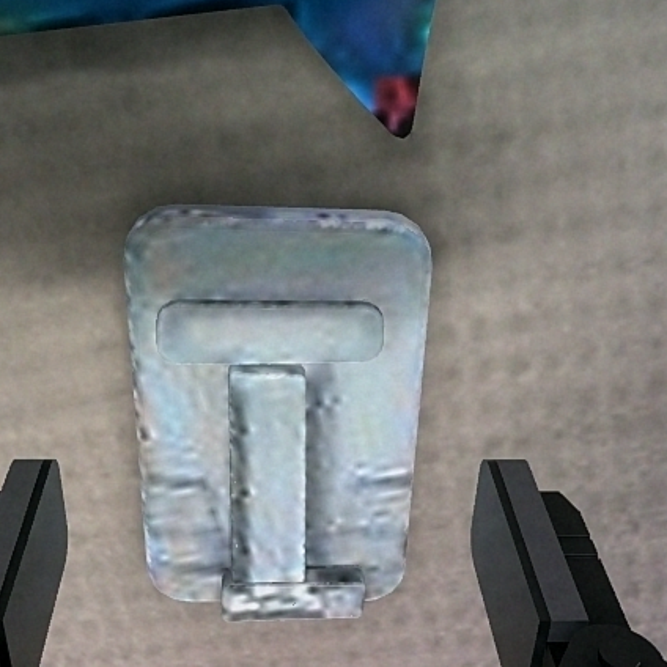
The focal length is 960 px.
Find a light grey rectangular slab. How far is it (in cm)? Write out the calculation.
Location: (216, 309)
Endpoints: (135, 410), (418, 418)
Size in the image = √((418 − 135)² + (418 − 410)²) = 283 px
Actual size ≈ 6.6 cm
Distance from the camera = focal length × actual size / size in the image = 960 × 6.6 / 283 = 22.4 cm
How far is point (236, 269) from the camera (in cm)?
20.6
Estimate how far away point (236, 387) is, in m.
0.215
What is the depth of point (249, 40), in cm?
19.0
